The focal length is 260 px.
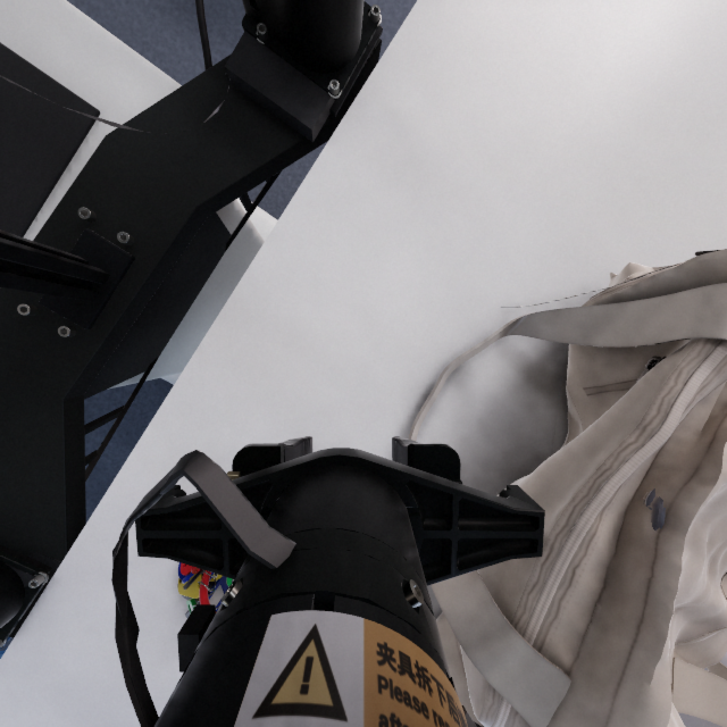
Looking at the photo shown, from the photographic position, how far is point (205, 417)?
0.833ft

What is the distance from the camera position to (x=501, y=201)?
0.27 metres

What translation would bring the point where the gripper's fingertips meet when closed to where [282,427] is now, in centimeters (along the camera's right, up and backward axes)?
(-7.4, -0.4, -7.1)

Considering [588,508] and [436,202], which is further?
[436,202]

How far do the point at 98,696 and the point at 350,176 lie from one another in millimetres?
587

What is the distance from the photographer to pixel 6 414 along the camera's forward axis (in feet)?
0.78

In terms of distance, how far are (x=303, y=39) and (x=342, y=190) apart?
10.3cm

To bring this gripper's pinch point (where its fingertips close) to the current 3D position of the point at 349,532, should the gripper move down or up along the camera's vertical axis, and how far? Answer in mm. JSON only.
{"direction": "up", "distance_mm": 19}

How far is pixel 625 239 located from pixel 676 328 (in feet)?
0.67

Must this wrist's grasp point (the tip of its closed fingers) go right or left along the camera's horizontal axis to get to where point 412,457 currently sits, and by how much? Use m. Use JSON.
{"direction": "right", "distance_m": 0.034}

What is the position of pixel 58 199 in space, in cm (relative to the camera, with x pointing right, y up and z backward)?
(-28.1, 15.1, -23.7)

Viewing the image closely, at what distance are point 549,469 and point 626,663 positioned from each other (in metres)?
0.10

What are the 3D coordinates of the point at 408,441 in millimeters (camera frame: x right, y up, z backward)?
(28, -48, -160)

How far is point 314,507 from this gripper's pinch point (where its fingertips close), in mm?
119

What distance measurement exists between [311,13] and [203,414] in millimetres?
332

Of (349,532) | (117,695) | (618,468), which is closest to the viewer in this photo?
(349,532)

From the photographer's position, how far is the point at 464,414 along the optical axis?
28.8cm

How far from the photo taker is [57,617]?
0.831ft

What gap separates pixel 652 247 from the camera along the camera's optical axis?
0.980ft

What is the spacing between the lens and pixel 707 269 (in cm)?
16.8

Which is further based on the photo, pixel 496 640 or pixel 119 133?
pixel 119 133

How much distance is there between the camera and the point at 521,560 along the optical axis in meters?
0.17

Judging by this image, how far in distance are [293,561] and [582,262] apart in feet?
1.26

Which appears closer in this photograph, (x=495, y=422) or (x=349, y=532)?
(x=349, y=532)

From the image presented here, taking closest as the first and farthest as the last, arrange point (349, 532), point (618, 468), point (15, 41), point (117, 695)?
point (349, 532)
point (618, 468)
point (15, 41)
point (117, 695)

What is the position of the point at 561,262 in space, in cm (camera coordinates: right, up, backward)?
(22.1, 11.2, -28.6)

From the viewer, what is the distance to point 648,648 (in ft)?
0.39
